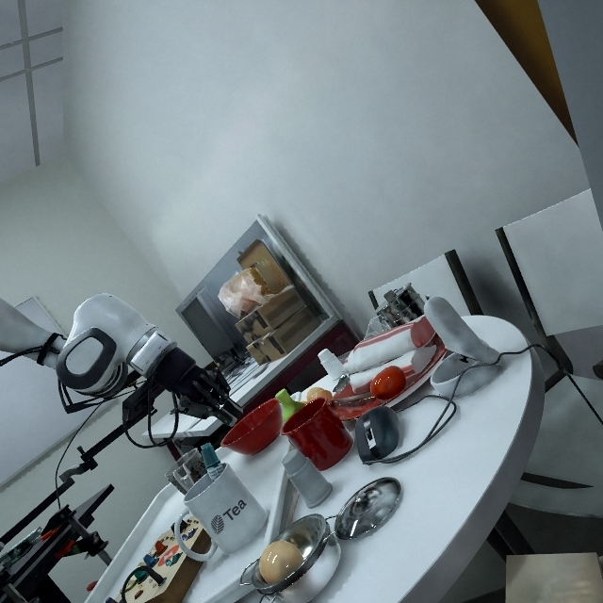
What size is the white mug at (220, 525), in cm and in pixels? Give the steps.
Actual size ≈ 11.7 cm
Endpoints: (190, 488), (239, 549)
Size in the image = √((239 − 190)² + (549 − 488)²) = 78 px
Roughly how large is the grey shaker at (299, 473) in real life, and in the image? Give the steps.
Actual size ≈ 7.8 cm
Endpoints: (284, 456), (324, 501)
Size in the image = √((324 − 284)² + (501 − 456)²) = 60 px
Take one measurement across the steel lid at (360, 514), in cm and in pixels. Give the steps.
Actual size ≈ 9.3 cm
Endpoints: (338, 537), (396, 479)
Size in the image = √((396 − 338)² + (537 − 479)²) = 82 px
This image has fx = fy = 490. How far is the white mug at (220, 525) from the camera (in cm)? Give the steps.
Depth = focal length × actual size ÷ size in the image = 490 × 11.7 ÷ 78 = 73.5 cm
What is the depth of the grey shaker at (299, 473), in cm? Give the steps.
Depth = focal length × actual size ÷ size in the image = 490 × 7.8 ÷ 60 = 63.7 cm
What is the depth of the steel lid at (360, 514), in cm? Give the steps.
Depth = focal length × actual size ÷ size in the image = 490 × 9.3 ÷ 82 = 55.6 cm
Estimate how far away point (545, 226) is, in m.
1.139
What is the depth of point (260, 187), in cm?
212.1
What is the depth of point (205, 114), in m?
2.095
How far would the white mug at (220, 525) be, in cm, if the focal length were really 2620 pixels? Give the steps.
Depth = focal length × actual size ÷ size in the image = 2620 × 11.7 ÷ 78 = 393.0 cm
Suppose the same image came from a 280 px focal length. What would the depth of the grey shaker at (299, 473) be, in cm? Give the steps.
Depth = focal length × actual size ÷ size in the image = 280 × 7.8 ÷ 60 = 36.4 cm
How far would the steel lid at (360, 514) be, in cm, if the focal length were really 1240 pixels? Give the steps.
Depth = focal length × actual size ÷ size in the image = 1240 × 9.3 ÷ 82 = 140.6 cm
